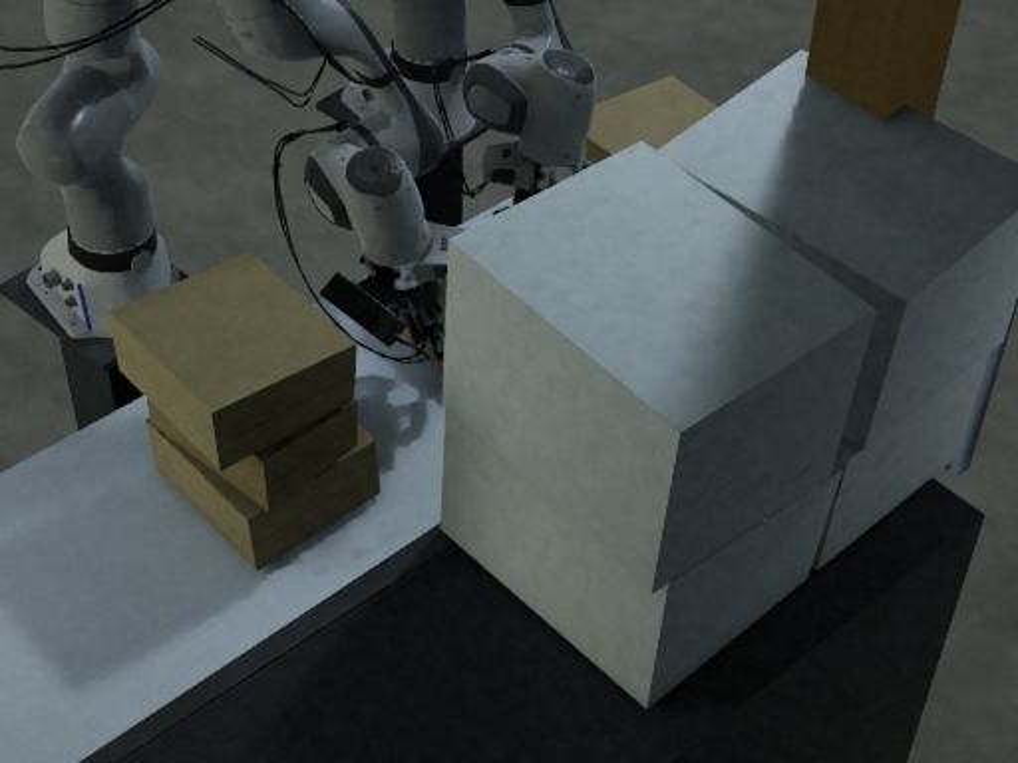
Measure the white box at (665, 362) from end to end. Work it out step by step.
Physical size ≈ 45.9 cm
Endpoints: (501, 212), (807, 491)
Size in pixels = √((807 - 501)² + (491 - 212)²) = 414 px
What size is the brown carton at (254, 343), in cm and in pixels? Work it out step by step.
Physical size ≈ 22.5 cm
Endpoints: (149, 400), (317, 310)
Size in pixels = √((317 - 149)² + (400 - 310)²) = 191 px
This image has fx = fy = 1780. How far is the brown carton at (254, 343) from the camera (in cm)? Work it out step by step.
Distance from the camera = focal length × physical size / size in pixels = 1780 × 22.5 / 191 = 209.7 cm
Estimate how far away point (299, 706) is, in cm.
203.5
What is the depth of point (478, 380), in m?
1.99
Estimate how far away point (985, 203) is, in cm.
201.8
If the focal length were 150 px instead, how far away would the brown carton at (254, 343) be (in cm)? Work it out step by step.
Distance from the camera = focal length × physical size / size in pixels = 150 × 22.5 / 191 = 17.7 cm
